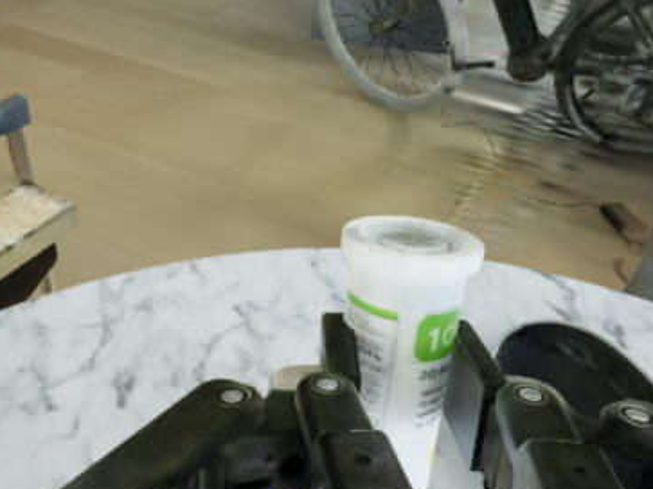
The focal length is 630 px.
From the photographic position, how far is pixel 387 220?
0.165m

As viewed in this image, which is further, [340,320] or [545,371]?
[545,371]

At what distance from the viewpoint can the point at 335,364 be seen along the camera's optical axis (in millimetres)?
136

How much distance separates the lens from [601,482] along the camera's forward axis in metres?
0.093

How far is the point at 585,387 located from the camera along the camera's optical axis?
1.448 feet

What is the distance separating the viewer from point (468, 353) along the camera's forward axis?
14.7cm

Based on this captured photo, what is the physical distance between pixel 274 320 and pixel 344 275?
0.081m

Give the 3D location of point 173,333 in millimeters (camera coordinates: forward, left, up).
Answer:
(460, 113, -66)

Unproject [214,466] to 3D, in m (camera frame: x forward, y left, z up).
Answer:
(0.114, 0.021, -0.041)

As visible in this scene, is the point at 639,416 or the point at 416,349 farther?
the point at 416,349

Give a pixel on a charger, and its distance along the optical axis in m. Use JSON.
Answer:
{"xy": [639, 232], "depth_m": 1.919}

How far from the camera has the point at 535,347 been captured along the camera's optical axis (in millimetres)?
464

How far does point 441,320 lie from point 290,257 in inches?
15.66

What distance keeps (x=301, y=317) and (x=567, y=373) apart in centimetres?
19.6

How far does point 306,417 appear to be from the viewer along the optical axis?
0.111m

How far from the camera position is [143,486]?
9.0 centimetres

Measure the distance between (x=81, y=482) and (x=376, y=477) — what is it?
0.139 feet

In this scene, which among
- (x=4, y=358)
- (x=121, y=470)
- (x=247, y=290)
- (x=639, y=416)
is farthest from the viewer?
(x=247, y=290)
